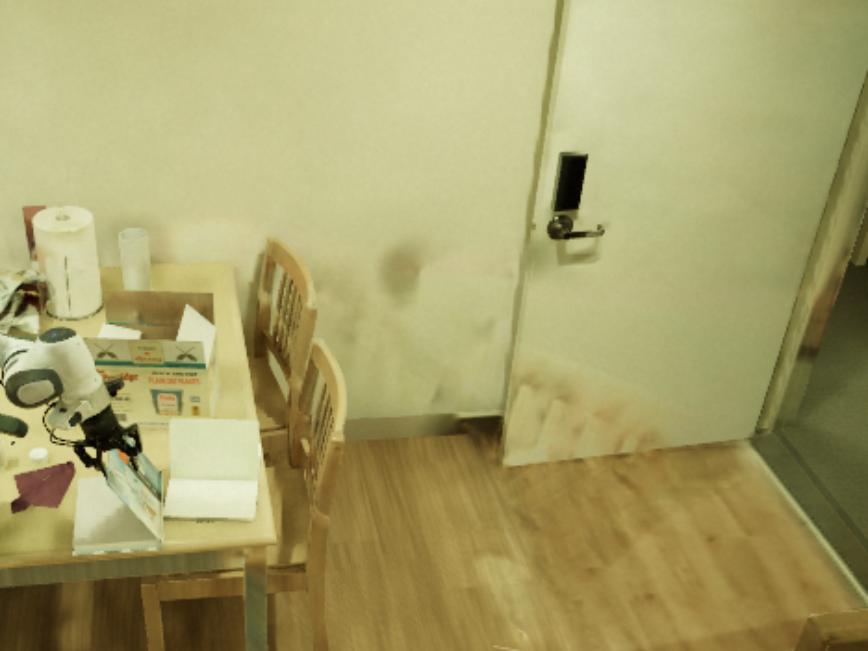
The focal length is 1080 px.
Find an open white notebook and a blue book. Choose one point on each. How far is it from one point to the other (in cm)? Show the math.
Open white notebook: at (229, 472), depth ≈ 255.7 cm
Blue book: at (114, 523), depth ≈ 239.9 cm
Gap across the image ≈ 26.4 cm
Depth gap = 255.7 − 239.9 = 15.8 cm
Distance = √(gap across the image² + depth gap²) = √(26.4² + 15.8²) = 30.8 cm
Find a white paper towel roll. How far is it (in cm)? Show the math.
Pixel: (84, 275)
Edges: (62, 220), (76, 316)
Size in pixels = √((76 − 62)² + (316 − 220)²) = 97 px
Physical size ≈ 28.5 cm
Distance from the camera = focal length × physical size ÷ size in pixels = 1080 × 28.5 ÷ 97 = 317.3 cm
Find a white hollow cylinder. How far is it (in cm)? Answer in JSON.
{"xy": [138, 260], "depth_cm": 308.6}
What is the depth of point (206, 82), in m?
3.16
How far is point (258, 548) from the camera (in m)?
2.44
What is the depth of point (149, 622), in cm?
283.2
